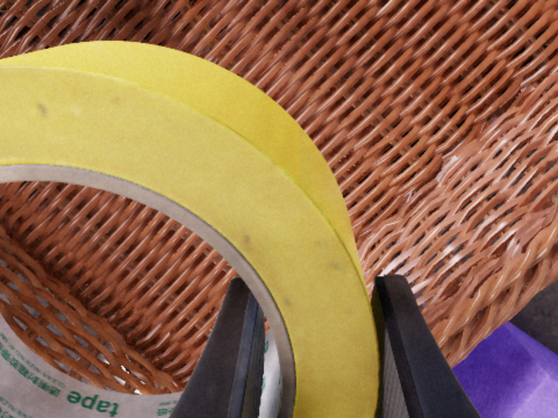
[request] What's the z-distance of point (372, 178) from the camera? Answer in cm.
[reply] 23.1 cm
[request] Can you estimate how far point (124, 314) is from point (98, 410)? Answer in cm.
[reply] 9.5 cm
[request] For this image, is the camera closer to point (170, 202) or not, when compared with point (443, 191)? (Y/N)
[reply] Y
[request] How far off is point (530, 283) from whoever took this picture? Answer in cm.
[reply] 18.4 cm
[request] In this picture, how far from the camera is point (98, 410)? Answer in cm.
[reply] 15.2 cm
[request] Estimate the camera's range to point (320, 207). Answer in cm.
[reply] 9.4 cm
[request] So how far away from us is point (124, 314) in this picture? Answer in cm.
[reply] 24.5 cm
